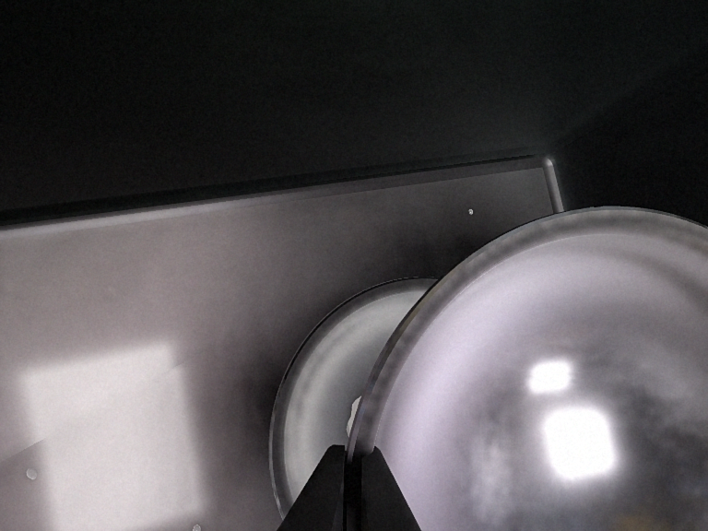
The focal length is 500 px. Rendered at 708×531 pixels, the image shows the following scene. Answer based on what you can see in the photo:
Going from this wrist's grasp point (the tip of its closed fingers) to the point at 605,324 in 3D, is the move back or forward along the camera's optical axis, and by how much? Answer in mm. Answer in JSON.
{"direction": "forward", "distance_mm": 38}

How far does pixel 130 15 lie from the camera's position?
0.347 ft

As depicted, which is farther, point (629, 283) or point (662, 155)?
point (662, 155)

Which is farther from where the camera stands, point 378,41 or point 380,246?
point 380,246

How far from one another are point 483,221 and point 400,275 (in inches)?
2.18

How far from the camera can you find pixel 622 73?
19.4cm

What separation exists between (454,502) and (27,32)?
15.4 centimetres

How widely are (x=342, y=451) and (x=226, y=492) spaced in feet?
0.475

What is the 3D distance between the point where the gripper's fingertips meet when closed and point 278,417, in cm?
7.5

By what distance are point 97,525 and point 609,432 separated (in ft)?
0.641

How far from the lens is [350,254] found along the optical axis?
24.5 centimetres

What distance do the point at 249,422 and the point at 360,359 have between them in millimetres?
56

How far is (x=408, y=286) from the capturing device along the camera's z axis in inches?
7.60

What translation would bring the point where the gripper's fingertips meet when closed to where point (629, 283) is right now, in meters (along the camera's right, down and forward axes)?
(0.071, -0.038, 0.026)

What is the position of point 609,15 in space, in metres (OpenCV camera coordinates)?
(0.075, -0.073, 0.148)

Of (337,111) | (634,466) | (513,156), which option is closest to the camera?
(634,466)

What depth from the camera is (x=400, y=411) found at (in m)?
0.127

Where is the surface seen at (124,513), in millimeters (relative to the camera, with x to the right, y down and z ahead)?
(-94, 102, 206)

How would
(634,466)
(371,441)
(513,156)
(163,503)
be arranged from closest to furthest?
(371,441), (634,466), (163,503), (513,156)

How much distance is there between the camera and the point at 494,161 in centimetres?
27.0

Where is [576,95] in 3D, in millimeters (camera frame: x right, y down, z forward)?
(92, -70, 208)

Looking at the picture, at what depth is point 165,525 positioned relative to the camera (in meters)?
0.209

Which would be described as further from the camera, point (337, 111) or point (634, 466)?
point (337, 111)

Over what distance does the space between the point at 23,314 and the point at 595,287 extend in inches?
8.33

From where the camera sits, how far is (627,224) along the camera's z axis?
107 millimetres

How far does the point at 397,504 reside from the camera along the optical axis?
0.077 metres

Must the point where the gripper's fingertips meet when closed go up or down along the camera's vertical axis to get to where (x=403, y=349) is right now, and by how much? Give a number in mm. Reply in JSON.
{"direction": "up", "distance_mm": 26}
